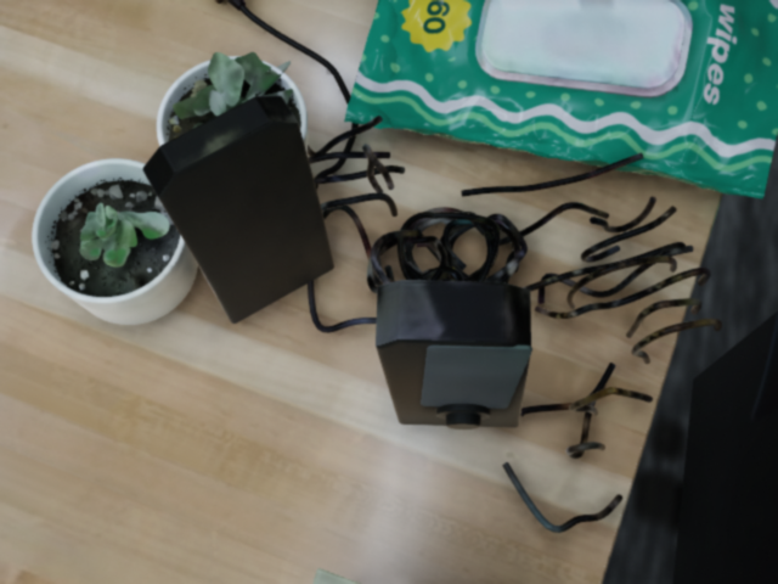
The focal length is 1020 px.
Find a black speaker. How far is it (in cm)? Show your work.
Location: (246, 251)
Edge pixels: (184, 242), (311, 171)
Span in pixels = √((311 − 184)² + (242 − 171)²) = 145 px
Actual span ≈ 6.6 cm
Depth = focal length × actual span / span in pixels = 1020 × 6.6 / 145 = 46.4 cm
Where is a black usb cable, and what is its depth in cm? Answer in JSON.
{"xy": [238, 3], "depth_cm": 63.1}
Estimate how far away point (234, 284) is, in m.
0.53
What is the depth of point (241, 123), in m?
0.42
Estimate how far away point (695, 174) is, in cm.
57.3
